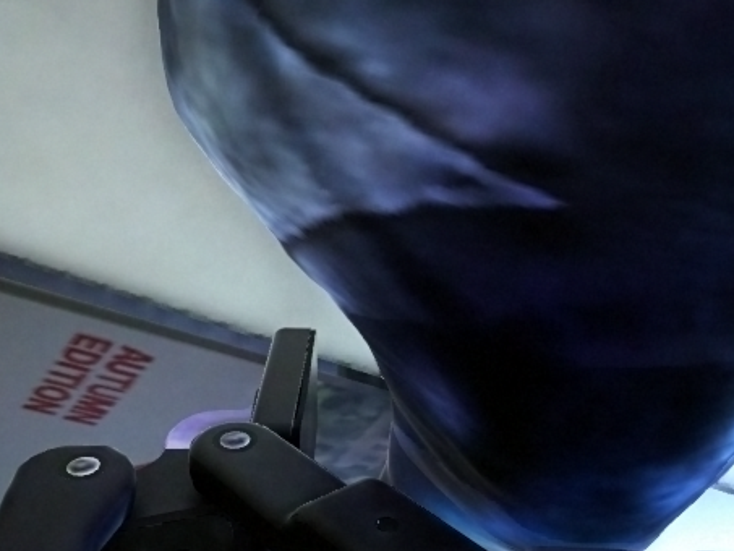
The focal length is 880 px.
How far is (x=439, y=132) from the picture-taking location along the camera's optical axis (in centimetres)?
9.7

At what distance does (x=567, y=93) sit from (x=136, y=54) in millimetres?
59

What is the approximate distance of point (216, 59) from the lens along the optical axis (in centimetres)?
9.8

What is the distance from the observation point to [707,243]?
0.10m

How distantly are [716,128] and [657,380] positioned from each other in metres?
0.03

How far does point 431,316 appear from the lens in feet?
0.37

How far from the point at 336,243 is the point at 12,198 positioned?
2.37 inches

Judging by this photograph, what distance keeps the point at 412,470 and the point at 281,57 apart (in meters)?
0.09

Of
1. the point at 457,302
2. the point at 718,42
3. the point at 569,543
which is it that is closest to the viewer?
the point at 718,42

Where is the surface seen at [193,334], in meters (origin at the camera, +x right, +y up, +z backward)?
(-0.033, -0.011, -0.167)

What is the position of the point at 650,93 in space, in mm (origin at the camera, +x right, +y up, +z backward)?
(29, 19, -90)

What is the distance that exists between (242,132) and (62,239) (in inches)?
2.33

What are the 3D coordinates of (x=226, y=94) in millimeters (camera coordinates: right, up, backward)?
(-16, 21, -101)

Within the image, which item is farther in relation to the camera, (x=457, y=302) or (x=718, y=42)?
(x=457, y=302)

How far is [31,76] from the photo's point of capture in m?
0.12

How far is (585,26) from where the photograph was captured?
0.09 m

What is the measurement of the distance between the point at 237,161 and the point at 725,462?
0.07m

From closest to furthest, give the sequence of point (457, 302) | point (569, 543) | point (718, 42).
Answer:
point (718, 42)
point (457, 302)
point (569, 543)

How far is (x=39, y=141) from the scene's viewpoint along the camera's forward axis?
130mm

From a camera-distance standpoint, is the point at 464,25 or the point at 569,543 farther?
the point at 569,543

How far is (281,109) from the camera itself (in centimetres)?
10.0

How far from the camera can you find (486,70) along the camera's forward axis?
0.09 meters
